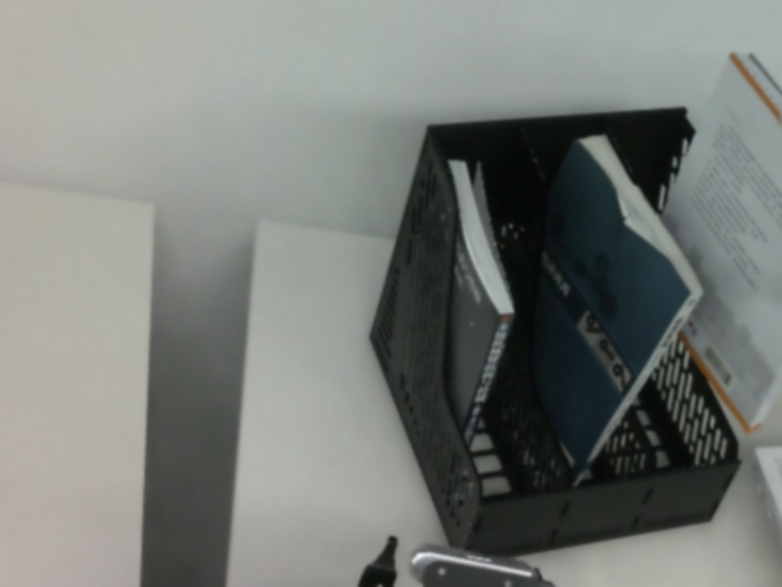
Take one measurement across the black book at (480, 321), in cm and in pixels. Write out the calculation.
Physical size ≈ 20.2 cm
Opposite edges: (480, 172), (480, 417)
Apparent size = 417 - 172 = 245 px
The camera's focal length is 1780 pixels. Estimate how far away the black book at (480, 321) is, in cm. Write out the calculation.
Depth = focal length · physical size / apparent size = 1780 · 20.2 / 245 = 146.8 cm
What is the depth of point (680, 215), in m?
1.512
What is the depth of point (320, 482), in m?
1.521
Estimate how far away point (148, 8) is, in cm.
154.8
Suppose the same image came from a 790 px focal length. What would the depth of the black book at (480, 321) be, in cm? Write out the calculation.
Depth = focal length · physical size / apparent size = 790 · 20.2 / 245 = 65.1 cm
